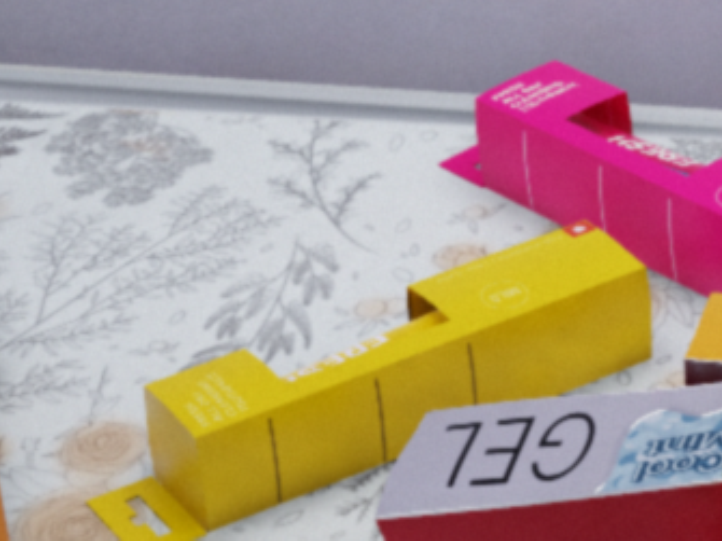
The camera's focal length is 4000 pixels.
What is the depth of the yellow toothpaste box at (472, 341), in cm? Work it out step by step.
Actual size: about 15.9 cm
Edges: (153, 468), (646, 273)
Size in the image = sqrt((646 - 153)^2 + (468 - 273)^2) = 530 px
Distance = focal length * actual size / size in the image = 4000 * 15.9 / 530 = 120.0 cm
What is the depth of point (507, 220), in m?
1.302
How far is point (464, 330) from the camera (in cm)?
118.1
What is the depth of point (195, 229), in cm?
130.9
